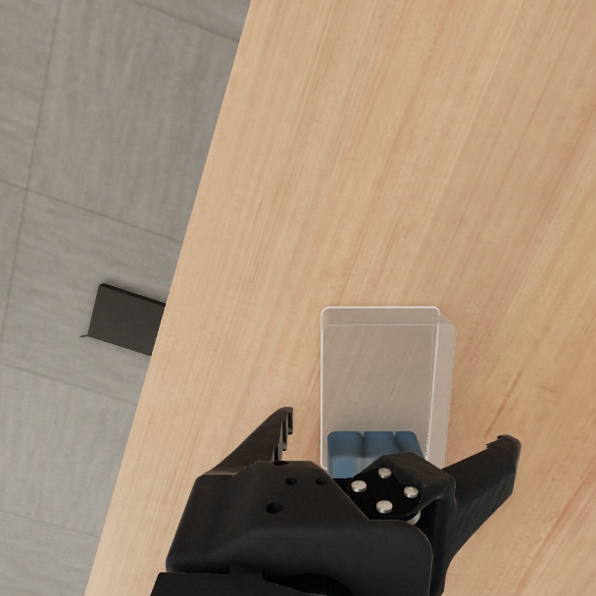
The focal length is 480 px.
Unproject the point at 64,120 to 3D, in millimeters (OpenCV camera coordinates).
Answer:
(-438, -334, 920)

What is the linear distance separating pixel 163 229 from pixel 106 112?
0.770 ft

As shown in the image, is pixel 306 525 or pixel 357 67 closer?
pixel 306 525

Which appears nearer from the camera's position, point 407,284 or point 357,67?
point 357,67

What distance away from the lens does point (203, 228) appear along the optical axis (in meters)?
0.213

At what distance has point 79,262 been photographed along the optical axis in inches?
38.99

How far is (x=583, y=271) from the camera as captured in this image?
21.3 centimetres

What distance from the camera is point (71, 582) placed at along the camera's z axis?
3.964 ft

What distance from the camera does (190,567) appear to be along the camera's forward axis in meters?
0.112

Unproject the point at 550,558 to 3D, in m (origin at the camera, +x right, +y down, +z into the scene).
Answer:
(0.140, 0.145, 0.255)

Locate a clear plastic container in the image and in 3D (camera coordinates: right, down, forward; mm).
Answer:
(364, 358), at (32, 29, 225)

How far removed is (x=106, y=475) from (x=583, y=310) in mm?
1153

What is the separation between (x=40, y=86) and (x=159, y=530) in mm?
920

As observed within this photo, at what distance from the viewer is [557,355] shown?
22.4 centimetres

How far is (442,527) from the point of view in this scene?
0.133 m

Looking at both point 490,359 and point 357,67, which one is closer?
point 357,67

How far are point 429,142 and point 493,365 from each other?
0.108 metres

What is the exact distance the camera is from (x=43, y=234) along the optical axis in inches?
38.49
